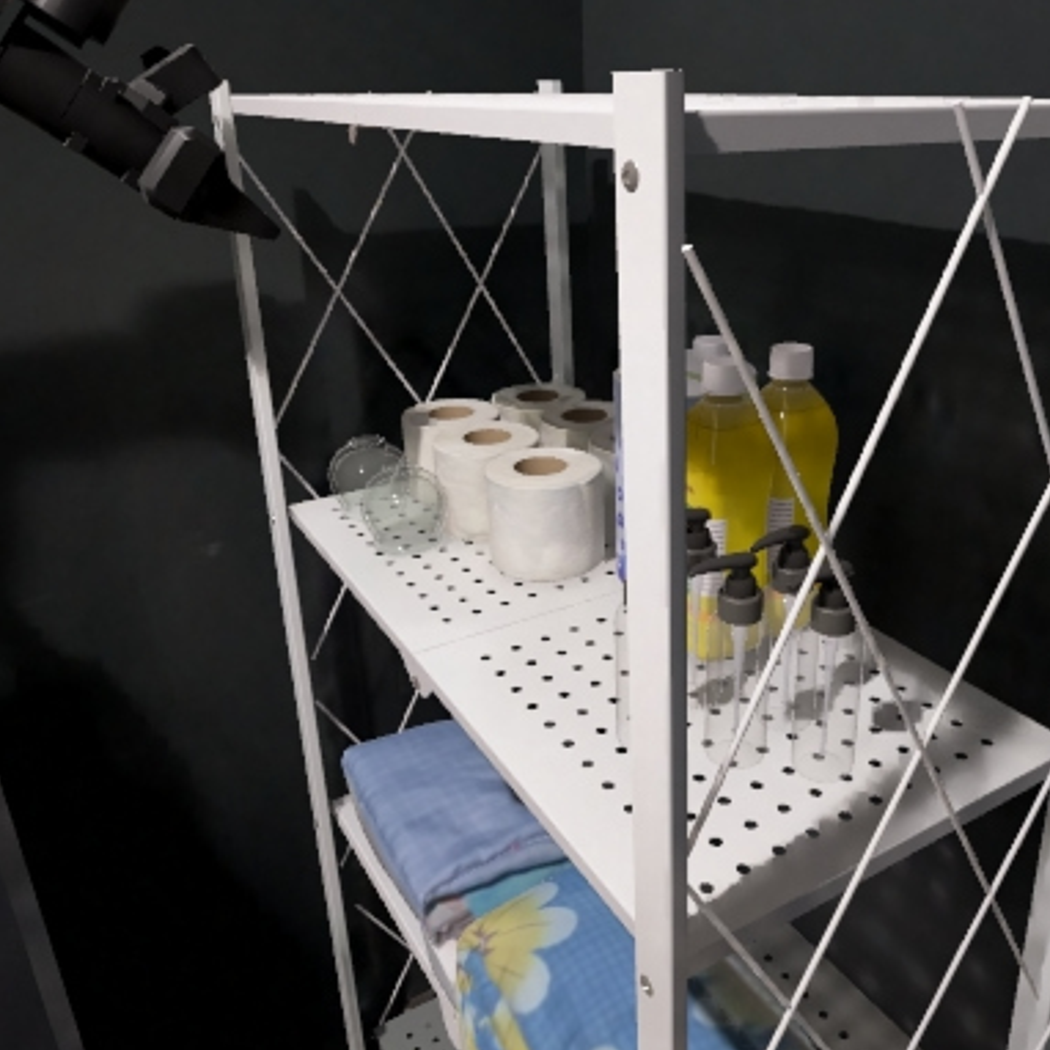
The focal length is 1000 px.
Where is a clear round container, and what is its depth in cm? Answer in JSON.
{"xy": [408, 509], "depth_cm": 88.9}
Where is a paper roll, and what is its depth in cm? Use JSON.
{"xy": [551, 540], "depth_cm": 84.6}
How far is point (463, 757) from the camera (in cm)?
101.6
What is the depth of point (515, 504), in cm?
83.6
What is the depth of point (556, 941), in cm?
78.6
